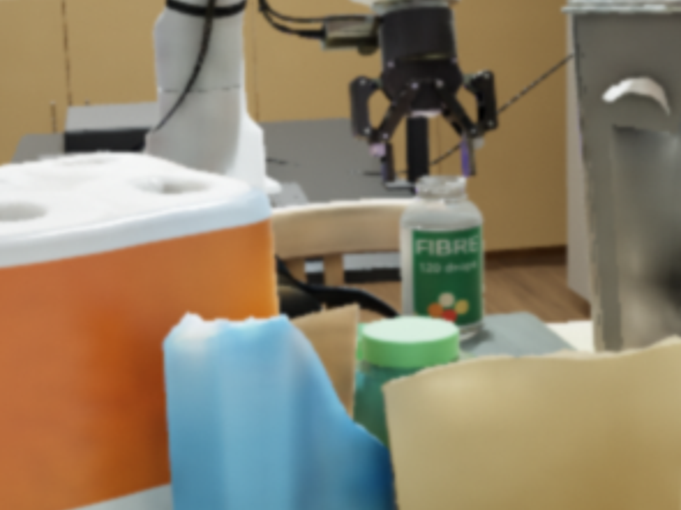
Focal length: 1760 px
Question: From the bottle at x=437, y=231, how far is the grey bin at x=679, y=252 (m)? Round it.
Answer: about 0.3 meters

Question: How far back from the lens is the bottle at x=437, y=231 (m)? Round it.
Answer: about 1.7 meters

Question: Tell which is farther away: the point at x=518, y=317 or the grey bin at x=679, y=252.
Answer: the point at x=518, y=317

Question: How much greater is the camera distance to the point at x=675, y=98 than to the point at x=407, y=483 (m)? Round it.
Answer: about 0.5 meters

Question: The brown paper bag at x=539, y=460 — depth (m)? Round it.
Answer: about 1.0 meters

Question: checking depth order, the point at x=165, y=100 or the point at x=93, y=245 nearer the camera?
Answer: the point at x=93, y=245

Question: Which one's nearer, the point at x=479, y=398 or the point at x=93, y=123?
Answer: the point at x=479, y=398

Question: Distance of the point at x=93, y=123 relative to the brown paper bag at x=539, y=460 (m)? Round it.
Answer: about 2.0 meters

